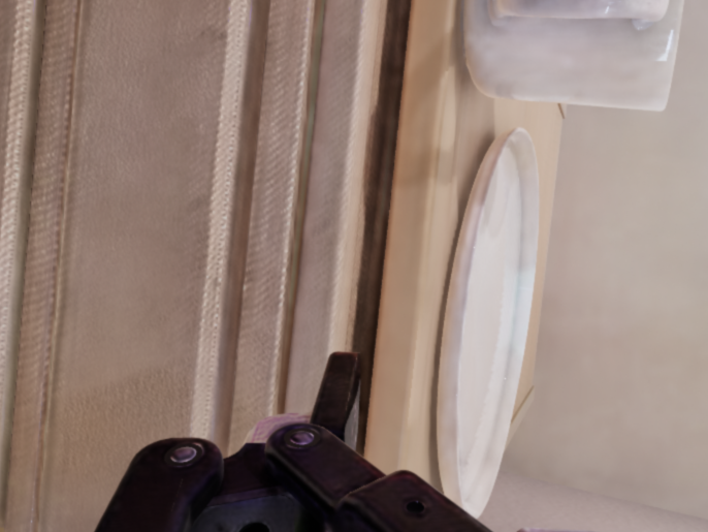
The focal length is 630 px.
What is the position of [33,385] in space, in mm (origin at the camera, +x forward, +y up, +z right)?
(368, -67, -179)

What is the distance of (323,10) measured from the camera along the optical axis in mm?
308

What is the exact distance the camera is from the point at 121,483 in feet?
0.32

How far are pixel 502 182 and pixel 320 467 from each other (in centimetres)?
36.0

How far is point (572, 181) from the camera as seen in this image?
0.83 m

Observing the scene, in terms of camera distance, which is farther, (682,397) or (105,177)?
(682,397)

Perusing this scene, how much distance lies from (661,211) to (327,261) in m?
0.64

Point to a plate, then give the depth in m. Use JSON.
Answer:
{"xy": [485, 230], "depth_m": 0.396}

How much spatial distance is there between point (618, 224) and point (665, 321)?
0.14m

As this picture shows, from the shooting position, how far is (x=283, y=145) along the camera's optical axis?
303 mm

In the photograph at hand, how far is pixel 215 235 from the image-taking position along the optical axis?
1.055ft

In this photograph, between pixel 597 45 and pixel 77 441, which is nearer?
pixel 597 45

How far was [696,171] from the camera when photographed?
2.536ft

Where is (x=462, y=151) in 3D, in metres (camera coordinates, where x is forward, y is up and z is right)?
(0.337, 0.062, 0.059)

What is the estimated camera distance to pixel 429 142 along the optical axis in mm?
295

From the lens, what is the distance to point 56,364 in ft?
1.19

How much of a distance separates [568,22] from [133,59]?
0.719ft

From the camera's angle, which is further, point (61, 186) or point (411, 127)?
point (61, 186)
